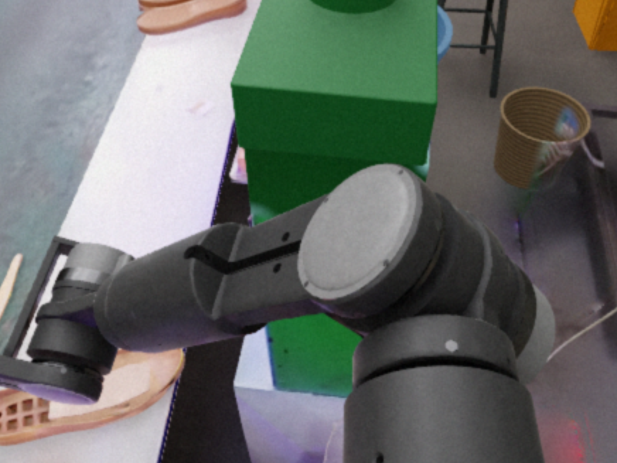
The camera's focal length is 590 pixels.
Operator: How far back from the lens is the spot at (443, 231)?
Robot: Roughly 320 millimeters
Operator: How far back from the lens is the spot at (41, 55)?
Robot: Roughly 1409 millimeters
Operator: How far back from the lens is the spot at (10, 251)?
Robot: Roughly 1036 millimeters
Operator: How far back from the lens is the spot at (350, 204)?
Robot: Roughly 340 millimeters
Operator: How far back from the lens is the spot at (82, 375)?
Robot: Roughly 547 millimeters
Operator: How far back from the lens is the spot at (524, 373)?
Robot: Roughly 374 millimeters
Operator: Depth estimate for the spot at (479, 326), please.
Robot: Roughly 305 millimeters
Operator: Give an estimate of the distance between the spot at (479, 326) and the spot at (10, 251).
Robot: Roughly 944 millimeters
